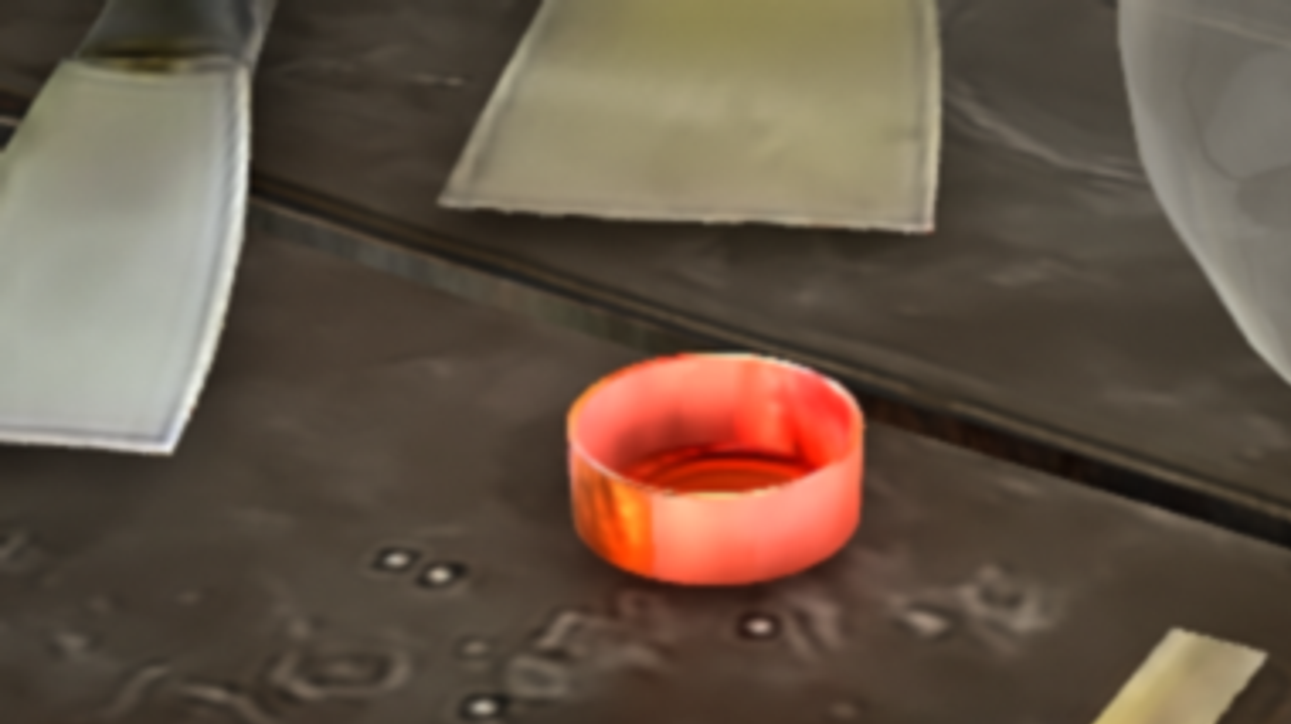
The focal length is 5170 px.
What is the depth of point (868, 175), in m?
0.592
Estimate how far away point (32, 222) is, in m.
0.577
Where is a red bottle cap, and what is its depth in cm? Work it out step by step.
Location: (684, 429)
Edge pixels: (570, 469), (862, 469)
Apparent size = 862 - 570 = 292 px
True size ≈ 3.0 cm
Distance from the camera = focal length * true size / apparent size = 5170 * 3.0 / 292 = 53.1 cm
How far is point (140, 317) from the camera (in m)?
0.561
